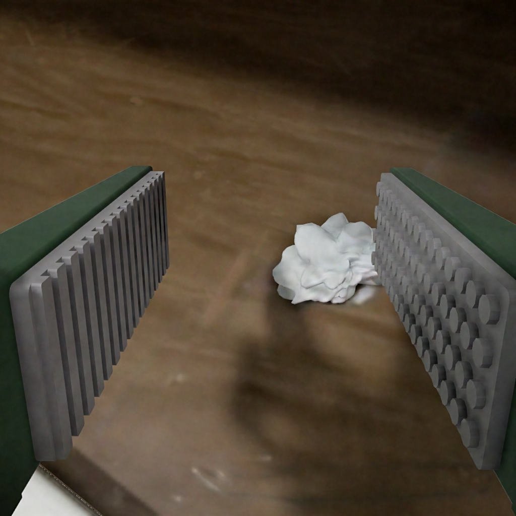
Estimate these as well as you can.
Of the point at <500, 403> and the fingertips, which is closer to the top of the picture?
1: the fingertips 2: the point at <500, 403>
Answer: 1: the fingertips
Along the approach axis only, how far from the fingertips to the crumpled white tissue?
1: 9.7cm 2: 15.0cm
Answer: 1: 9.7cm
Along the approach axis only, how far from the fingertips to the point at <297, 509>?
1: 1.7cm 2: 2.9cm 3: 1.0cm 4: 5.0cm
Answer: 4: 5.0cm
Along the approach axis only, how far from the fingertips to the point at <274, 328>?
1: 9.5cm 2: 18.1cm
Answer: 1: 9.5cm
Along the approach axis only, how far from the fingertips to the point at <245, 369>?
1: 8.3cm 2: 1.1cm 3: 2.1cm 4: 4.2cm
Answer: 1: 8.3cm
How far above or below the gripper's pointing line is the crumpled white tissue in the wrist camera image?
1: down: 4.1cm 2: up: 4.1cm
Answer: 1: down: 4.1cm
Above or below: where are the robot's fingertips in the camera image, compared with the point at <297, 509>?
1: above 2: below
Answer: 1: above
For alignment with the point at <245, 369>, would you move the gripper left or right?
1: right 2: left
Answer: 2: left
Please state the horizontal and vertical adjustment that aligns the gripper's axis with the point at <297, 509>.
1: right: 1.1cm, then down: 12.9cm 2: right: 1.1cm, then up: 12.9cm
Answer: 1: right: 1.1cm, then down: 12.9cm
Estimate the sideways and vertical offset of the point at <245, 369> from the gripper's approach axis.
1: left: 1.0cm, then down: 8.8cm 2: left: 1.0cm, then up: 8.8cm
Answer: 1: left: 1.0cm, then down: 8.8cm
